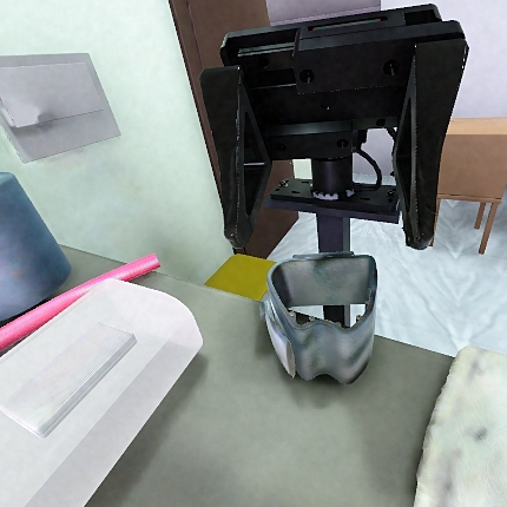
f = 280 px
- How wide is the grey curved band seen at (333, 284) where the fingers would close on it?
- 4.6cm
- how far away is the grey curved band seen at (333, 284) from the camera in this shot
- 13.0cm
